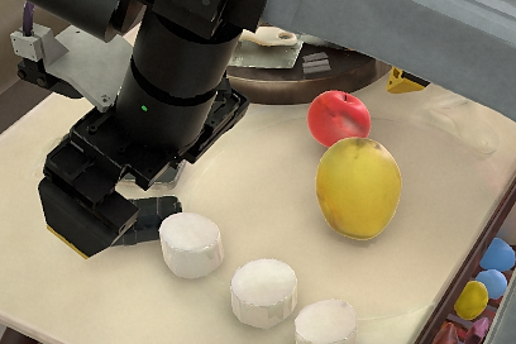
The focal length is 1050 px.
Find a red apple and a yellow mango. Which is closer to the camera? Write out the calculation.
Red apple: at (329, 114), depth ≈ 120.1 cm
Yellow mango: at (357, 173), depth ≈ 108.5 cm
Comparison: 108.5 < 120.1
Closer: yellow mango
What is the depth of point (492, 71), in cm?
53.8
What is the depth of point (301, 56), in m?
1.35
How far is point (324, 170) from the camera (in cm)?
110.6
